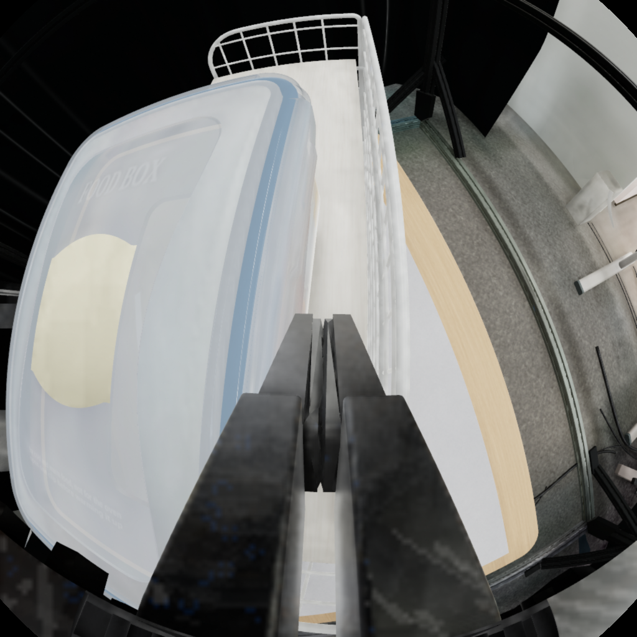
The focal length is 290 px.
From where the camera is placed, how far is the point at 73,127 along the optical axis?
2.255ft

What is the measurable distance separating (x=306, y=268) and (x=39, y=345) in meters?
0.10

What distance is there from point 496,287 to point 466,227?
0.827ft

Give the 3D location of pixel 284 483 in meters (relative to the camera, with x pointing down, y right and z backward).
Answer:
(0.013, -0.003, -0.021)

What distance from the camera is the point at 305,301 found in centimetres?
11.7

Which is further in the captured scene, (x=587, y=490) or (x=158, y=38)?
(x=587, y=490)

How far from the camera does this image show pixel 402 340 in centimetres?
9.1

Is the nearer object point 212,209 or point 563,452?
point 212,209

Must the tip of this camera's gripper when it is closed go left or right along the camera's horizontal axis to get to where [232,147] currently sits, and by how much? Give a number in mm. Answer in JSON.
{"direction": "left", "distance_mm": 24}

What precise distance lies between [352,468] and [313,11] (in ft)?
4.16

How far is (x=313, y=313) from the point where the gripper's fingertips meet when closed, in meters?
0.07

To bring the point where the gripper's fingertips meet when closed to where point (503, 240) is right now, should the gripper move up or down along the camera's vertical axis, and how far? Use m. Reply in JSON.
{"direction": "up", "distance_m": 0.295}

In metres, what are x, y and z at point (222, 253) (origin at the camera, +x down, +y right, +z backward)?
(-0.014, -0.021, -0.061)

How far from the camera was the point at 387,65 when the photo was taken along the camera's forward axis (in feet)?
3.31

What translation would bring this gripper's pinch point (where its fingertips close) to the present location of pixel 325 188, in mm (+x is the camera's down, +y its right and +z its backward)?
(-84, 3, -90)

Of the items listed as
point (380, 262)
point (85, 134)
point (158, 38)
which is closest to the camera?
point (380, 262)

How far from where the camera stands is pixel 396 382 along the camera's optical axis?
9.0cm

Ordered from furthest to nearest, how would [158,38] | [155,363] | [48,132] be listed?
[48,132] → [158,38] → [155,363]

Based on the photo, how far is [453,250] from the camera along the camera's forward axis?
958mm

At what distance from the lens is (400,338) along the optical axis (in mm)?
92

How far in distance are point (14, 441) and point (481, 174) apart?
142.2 centimetres

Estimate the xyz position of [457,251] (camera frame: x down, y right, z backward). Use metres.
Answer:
(-0.243, 0.501, -0.955)

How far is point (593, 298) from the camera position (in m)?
0.83

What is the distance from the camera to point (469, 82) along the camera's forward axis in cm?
91.1

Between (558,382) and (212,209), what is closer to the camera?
(212,209)

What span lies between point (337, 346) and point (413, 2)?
4.865ft

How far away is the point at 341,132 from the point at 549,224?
1.25 meters
